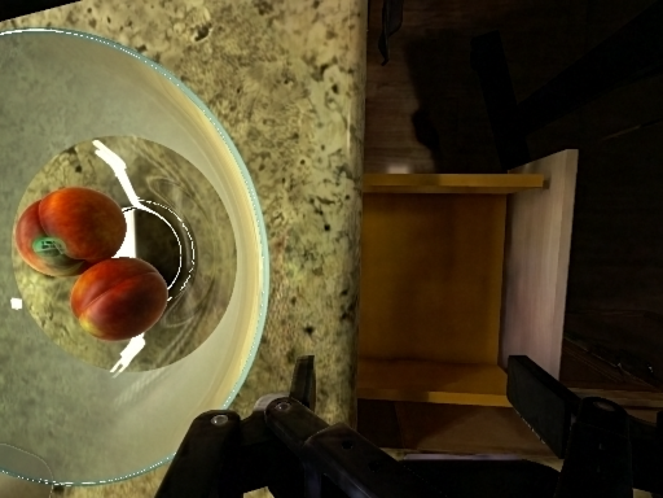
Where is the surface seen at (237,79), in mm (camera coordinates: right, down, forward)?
(-83, -149, 294)

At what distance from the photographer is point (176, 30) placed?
11.62 inches

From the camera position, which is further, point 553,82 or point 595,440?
point 553,82

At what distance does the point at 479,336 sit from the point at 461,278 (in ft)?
0.280

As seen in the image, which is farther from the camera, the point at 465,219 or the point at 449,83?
the point at 449,83

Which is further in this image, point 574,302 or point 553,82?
point 574,302

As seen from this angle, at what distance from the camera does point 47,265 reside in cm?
24.9

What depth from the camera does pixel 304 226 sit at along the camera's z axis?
0.983 ft

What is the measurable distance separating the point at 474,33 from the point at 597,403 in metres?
1.344

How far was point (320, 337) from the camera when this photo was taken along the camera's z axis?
1.005 feet

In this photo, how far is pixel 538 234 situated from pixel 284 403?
0.383m

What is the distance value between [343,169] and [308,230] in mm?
62

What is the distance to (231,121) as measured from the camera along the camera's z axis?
0.976 feet

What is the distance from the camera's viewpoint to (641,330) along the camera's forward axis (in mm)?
859

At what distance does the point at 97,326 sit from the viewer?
249mm

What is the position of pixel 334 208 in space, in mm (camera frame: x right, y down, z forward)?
(3, -36, 296)

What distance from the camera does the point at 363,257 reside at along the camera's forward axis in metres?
0.464
